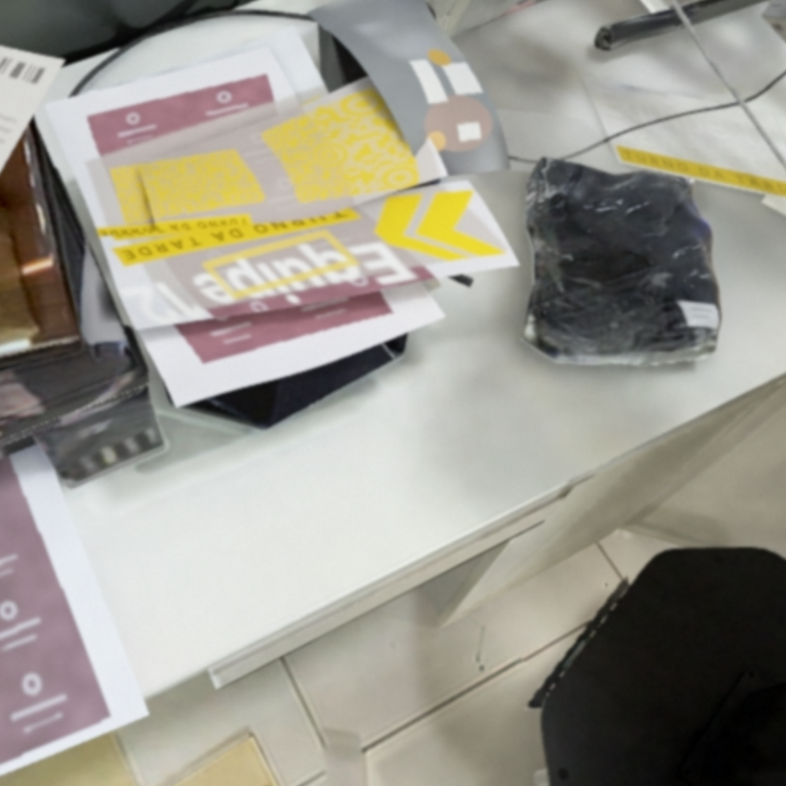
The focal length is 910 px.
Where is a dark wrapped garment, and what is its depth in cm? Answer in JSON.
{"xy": [629, 271], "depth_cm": 82.8}
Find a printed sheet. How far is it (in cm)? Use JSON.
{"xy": [232, 170], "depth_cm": 74.7}
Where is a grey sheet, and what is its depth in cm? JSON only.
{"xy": [384, 18], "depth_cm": 81.8}
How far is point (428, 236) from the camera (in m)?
0.699
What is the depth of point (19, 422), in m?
0.643
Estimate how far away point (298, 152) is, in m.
0.754
